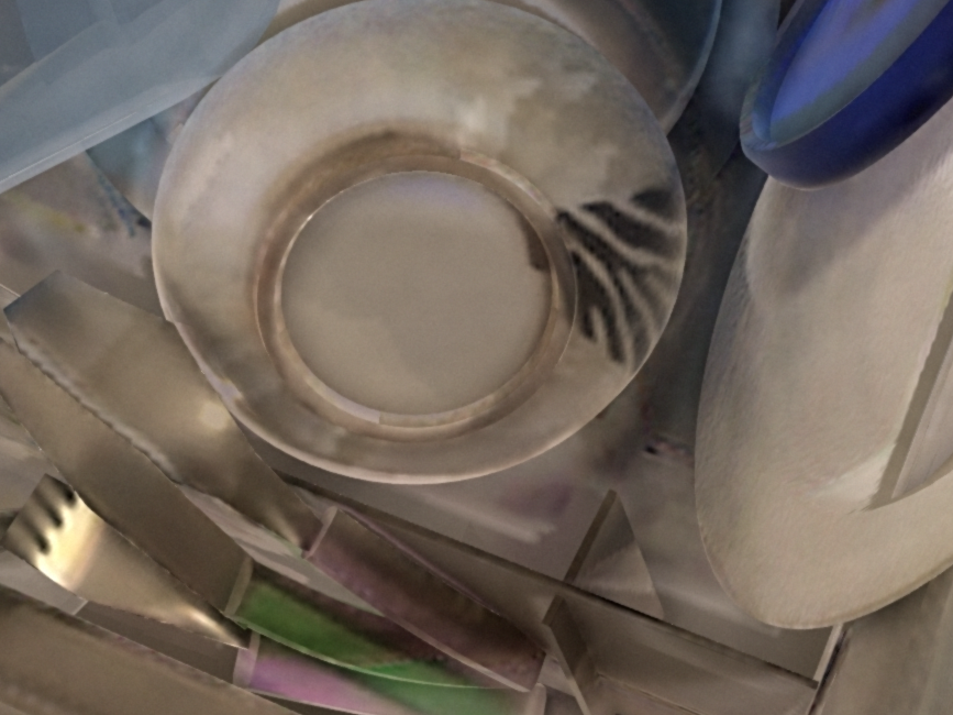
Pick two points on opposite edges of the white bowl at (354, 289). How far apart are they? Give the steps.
True size ~ 11.6 cm
Edge pixels: (283, 29), (561, 441)
Size in pixels = sqrt((561 - 283)**2 + (441 - 29)**2) = 497 px
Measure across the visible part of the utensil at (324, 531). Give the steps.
True size ~ 14.4 cm
Edge pixels: (35, 286), (505, 685)
Size in pixels = sqrt((505 - 35)**2 + (685 - 286)**2) = 617 px
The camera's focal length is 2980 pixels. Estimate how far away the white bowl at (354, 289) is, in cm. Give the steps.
Depth = focal length * true size / size in pixels = 2980 * 11.6 / 497 = 69.6 cm
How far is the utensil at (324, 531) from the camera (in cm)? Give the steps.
Depth = focal length * true size / size in pixels = 2980 * 14.4 / 617 = 69.5 cm
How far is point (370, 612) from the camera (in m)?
0.68
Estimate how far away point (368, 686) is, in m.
0.69
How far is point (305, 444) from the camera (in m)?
0.69
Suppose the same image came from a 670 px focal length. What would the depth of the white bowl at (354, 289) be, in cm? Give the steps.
Depth = focal length * true size / size in pixels = 670 * 11.6 / 497 = 15.6 cm
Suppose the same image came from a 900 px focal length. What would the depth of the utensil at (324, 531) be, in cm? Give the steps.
Depth = focal length * true size / size in pixels = 900 * 14.4 / 617 = 21.0 cm
